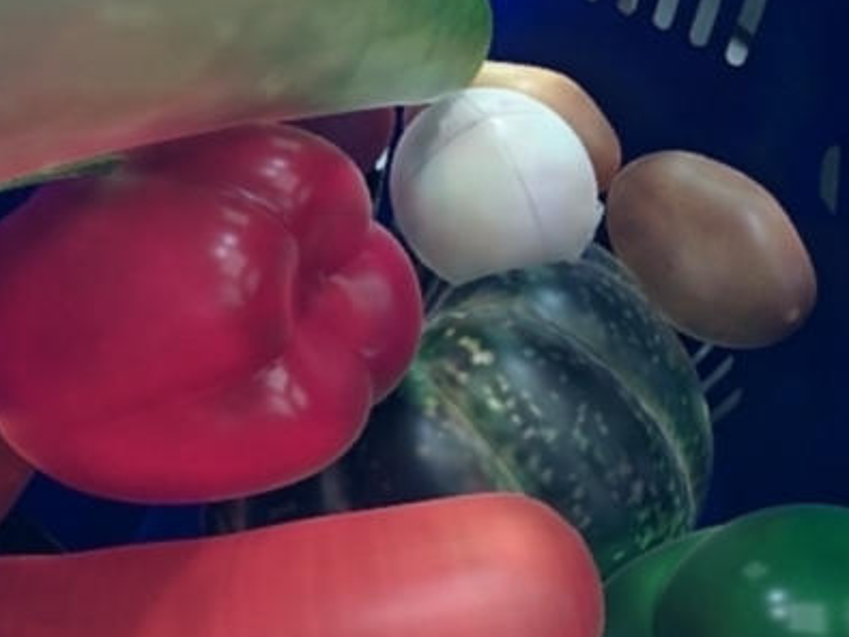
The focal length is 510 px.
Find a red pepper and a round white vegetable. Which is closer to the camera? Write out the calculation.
Red pepper: at (235, 381), depth ≈ 6.9 cm
Round white vegetable: at (463, 177), depth ≈ 12.0 cm
Depths: 6.9 < 12.0
Closer: red pepper
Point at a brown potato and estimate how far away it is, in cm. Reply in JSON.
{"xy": [716, 291], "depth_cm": 12.1}
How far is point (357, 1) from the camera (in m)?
0.073
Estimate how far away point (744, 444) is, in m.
0.129
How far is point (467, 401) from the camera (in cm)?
9.9
